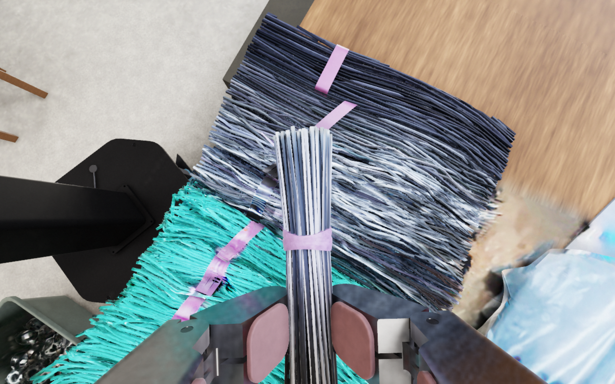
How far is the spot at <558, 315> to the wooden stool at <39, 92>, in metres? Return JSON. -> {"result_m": 1.851}
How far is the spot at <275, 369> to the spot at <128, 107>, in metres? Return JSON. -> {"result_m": 1.388}
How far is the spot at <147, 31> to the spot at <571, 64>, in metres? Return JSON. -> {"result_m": 1.591}
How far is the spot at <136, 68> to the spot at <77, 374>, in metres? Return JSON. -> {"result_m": 1.397}
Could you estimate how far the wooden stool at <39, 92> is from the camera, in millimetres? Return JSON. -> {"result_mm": 1131}
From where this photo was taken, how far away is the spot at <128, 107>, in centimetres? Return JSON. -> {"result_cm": 115.7}
